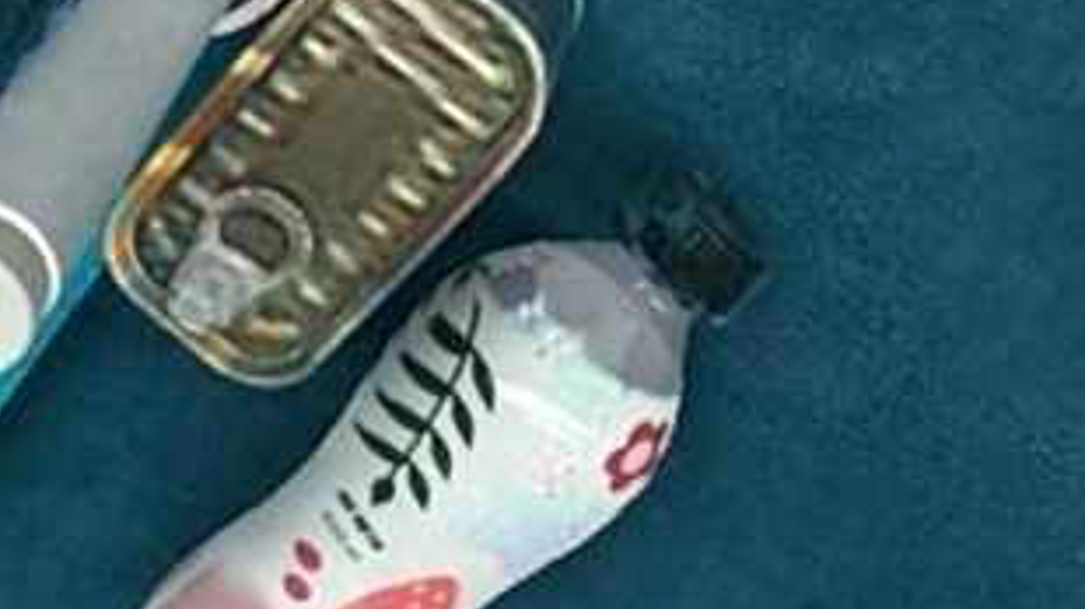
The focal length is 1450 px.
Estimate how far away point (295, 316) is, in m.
0.304
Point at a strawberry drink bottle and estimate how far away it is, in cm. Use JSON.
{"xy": [540, 428], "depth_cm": 32.7}
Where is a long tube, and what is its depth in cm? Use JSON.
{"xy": [64, 138], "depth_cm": 19.6}
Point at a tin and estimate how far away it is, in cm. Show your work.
Position in the image: (551, 15)
Endpoints: (252, 42), (454, 223)
Apparent span = √((454 - 252)² + (223 - 42)²) = 271 px
Real span ≈ 5.3 cm
Depth = focal length × real span / apparent span = 1450 × 5.3 / 271 = 28.4 cm
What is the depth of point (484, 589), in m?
0.356
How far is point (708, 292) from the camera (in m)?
0.333
